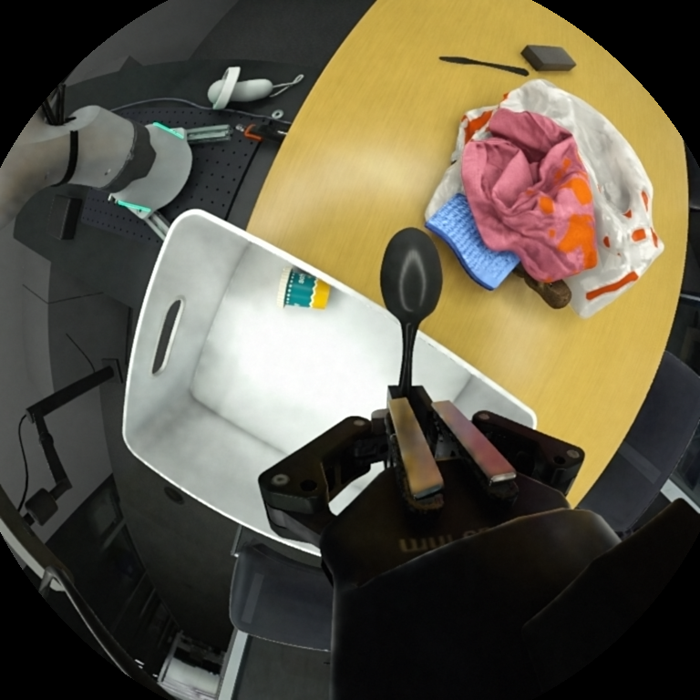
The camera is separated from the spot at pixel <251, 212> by 0.42 m.
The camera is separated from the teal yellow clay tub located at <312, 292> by 0.30 m.
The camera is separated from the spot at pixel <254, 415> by 0.39 m.
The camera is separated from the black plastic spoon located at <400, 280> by 0.14 m.
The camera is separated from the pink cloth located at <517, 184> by 0.22 m.
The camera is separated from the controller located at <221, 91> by 0.27 m.
